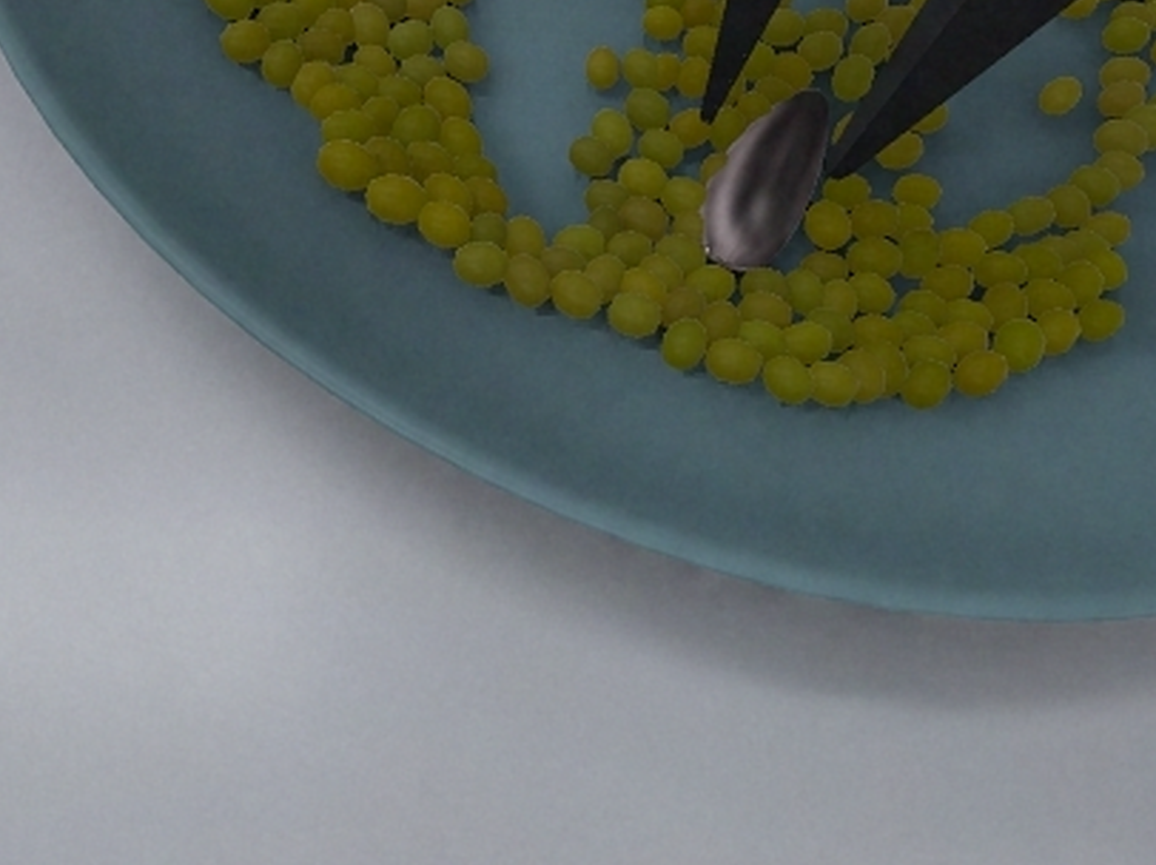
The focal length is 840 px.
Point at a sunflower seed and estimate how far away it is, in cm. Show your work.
Location: (761, 166)
Edges: (729, 151), (808, 201)
Span in pixels = √((808 - 729)² + (201 - 151)²) = 93 px
True span ≈ 1.0 cm
Distance from the camera = focal length × true span / span in pixels = 840 × 1.0 / 93 = 9.0 cm
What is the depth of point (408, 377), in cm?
6.2
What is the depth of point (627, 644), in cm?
7.7
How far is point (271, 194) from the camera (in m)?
0.072
